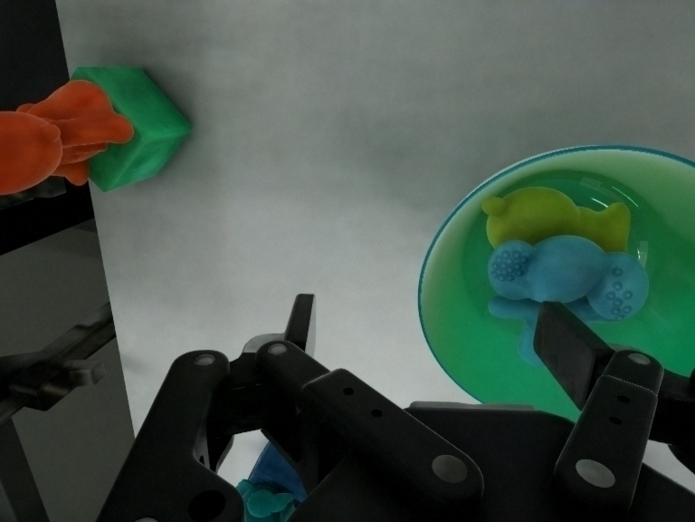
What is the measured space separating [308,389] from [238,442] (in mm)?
385

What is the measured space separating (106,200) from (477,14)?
1.004 ft

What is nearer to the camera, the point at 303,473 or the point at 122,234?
the point at 303,473

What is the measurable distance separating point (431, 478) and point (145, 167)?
11.49 inches

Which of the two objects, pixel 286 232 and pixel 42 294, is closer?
pixel 286 232

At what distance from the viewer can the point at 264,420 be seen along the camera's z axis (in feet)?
0.376

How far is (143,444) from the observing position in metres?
0.082

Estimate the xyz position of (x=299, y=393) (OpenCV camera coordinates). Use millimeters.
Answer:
(-11, 31, 97)

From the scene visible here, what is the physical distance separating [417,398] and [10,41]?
3.737ft

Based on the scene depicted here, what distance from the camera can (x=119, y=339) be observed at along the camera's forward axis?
1.349 feet

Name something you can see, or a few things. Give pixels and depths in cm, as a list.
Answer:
- orange toy [32,138]: 19.7 cm

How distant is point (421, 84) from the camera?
25.3 centimetres

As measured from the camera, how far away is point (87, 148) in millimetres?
242

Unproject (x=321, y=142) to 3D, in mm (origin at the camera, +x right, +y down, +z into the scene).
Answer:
(-17, -79, 283)

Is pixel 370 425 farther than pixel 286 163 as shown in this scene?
No

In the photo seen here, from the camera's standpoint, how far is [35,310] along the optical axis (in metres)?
1.559

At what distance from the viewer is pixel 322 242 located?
12.33 inches

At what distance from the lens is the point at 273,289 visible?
342 millimetres
